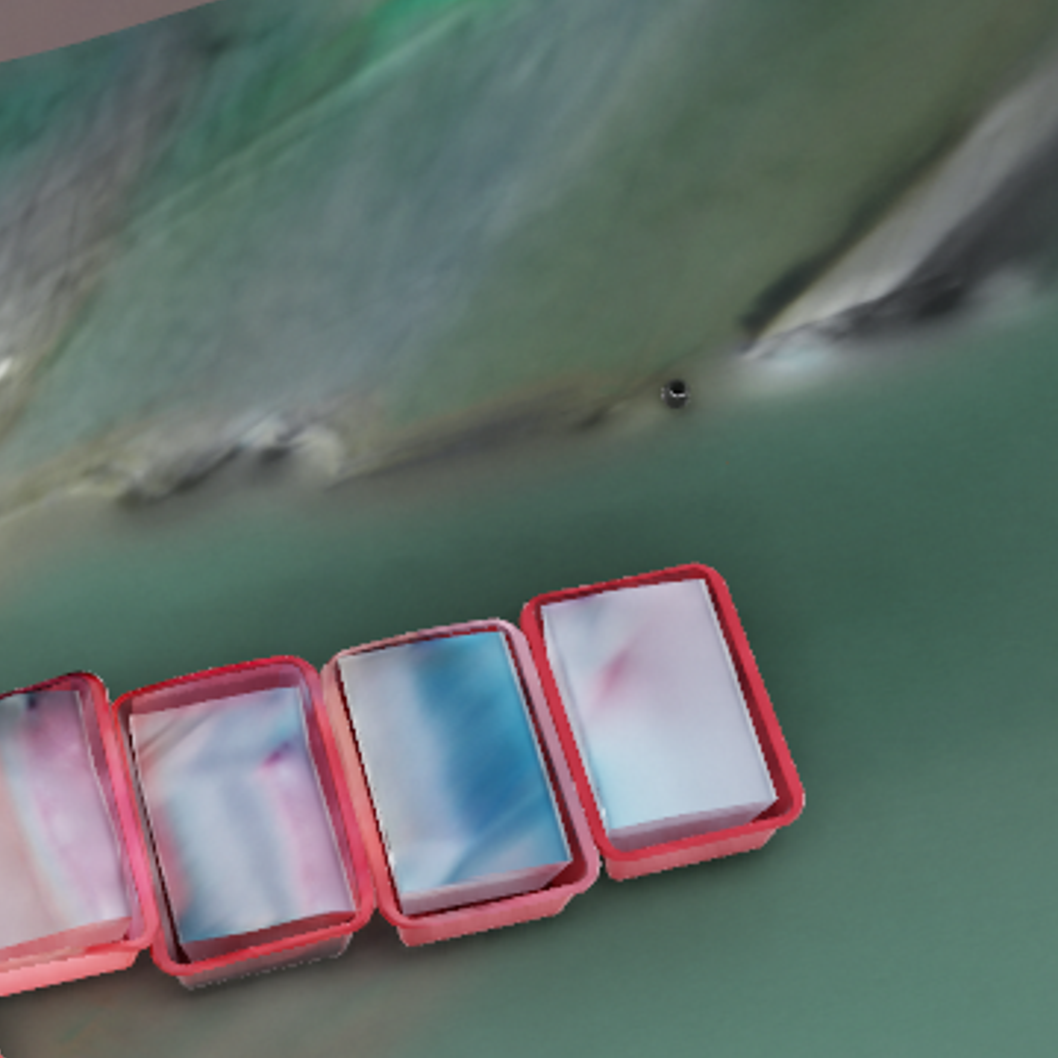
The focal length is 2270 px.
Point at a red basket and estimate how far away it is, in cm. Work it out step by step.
Location: (548, 739)
Edge pixels: (423, 630), (499, 925)
Size in the image = √((499 - 423)² + (925 - 630)²) = 305 px
True size ≈ 22.1 cm
Distance = focal length × true size / size in the image = 2270 × 22.1 / 305 = 164.5 cm
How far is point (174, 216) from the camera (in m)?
1.885
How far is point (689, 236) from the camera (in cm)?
189.1
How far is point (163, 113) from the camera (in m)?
1.933
